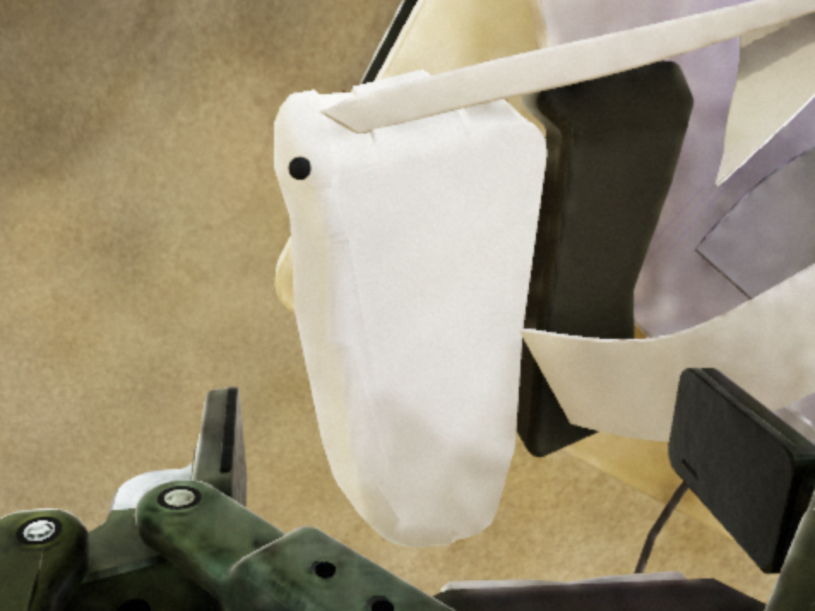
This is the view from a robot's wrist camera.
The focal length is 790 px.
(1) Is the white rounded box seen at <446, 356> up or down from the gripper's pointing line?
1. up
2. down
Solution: 2.
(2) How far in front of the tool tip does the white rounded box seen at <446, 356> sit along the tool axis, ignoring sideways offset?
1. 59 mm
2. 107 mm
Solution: 1.
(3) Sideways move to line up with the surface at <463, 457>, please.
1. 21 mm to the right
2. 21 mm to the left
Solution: 1.
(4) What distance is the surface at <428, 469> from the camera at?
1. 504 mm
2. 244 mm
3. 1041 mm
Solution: 2.
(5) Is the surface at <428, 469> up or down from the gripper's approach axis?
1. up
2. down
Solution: 2.
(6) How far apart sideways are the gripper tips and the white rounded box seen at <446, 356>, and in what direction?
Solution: 13 mm to the right
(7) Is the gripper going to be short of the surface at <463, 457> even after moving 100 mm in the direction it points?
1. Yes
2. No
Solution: 2.
